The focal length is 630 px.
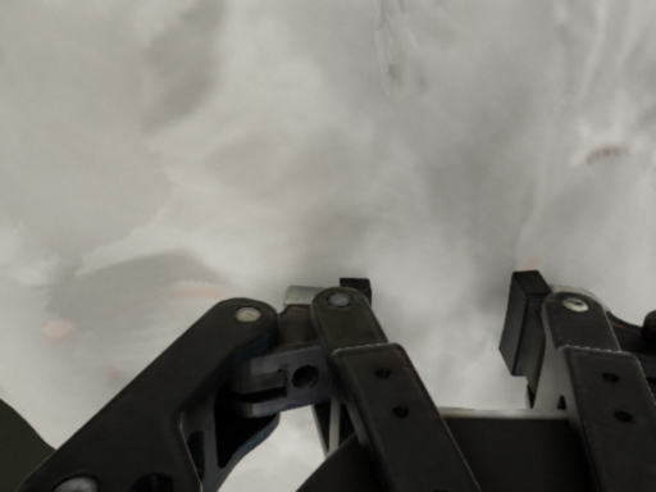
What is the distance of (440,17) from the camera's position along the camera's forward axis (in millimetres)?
112

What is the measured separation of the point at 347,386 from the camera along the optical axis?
97 millimetres

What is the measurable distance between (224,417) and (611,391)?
0.072 m

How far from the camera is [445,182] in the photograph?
0.130 metres

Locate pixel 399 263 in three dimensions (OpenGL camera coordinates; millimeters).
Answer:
(16, -4, -138)

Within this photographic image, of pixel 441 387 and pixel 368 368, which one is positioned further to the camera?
pixel 441 387

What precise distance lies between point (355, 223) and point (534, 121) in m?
0.042

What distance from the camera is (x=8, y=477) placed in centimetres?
79.7

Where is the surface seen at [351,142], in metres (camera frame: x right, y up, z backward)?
(0.005, 0.020, -0.121)

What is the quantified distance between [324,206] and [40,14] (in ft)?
0.215

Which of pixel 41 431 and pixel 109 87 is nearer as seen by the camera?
pixel 109 87

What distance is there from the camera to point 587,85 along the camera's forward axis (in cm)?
12.9

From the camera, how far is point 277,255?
14.0 cm

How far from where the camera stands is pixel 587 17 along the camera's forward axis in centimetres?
12.1

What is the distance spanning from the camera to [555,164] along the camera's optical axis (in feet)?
0.445

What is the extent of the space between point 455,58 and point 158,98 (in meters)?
0.056

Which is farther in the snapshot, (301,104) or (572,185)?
(572,185)

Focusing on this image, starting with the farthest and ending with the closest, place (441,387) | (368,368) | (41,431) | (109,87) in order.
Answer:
(41,431) > (441,387) > (109,87) > (368,368)

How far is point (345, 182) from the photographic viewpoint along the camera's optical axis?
127 millimetres

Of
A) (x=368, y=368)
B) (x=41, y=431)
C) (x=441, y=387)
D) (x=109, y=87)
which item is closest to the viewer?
(x=368, y=368)

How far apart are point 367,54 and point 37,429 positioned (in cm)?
15.6

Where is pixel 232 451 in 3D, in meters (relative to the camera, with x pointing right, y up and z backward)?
(-0.018, -0.039, -0.119)

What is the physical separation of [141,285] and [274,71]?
2.98 inches
